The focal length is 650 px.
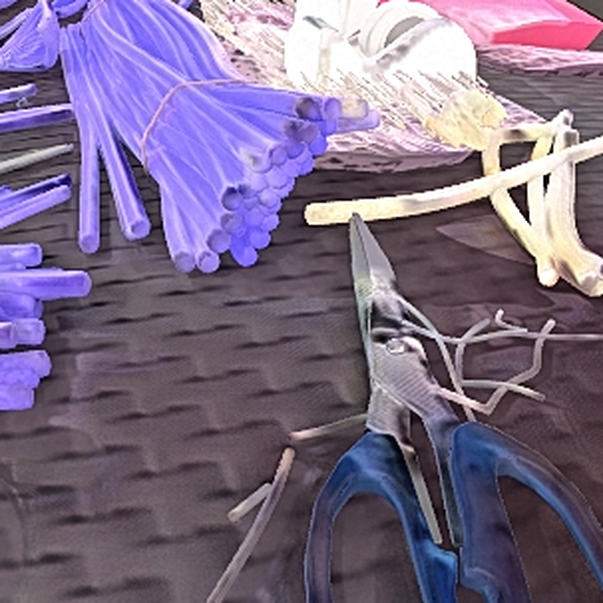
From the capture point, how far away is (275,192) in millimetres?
211

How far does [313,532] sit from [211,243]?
0.10 m

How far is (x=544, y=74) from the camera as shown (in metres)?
0.41

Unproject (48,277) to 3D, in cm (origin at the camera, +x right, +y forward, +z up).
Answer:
(-7.8, 19.1, 0.7)

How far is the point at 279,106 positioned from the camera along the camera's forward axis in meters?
0.21

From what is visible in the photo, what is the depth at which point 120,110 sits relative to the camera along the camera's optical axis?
30.0cm

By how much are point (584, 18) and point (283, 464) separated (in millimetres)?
420

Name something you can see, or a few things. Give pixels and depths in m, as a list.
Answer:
- cream pipe cleaners (582,269): 0.219 m

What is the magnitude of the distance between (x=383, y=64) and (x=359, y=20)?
0.06 meters

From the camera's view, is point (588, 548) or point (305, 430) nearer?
point (588, 548)

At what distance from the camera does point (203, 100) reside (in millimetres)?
239

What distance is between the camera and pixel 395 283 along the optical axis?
0.22 m

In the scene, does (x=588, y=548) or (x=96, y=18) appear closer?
(x=588, y=548)

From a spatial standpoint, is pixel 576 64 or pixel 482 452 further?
pixel 576 64

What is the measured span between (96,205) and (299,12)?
0.695 ft

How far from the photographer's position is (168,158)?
9.73 inches

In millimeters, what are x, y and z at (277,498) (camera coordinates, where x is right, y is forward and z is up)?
(-7, 160, -49)

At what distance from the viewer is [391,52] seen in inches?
12.63
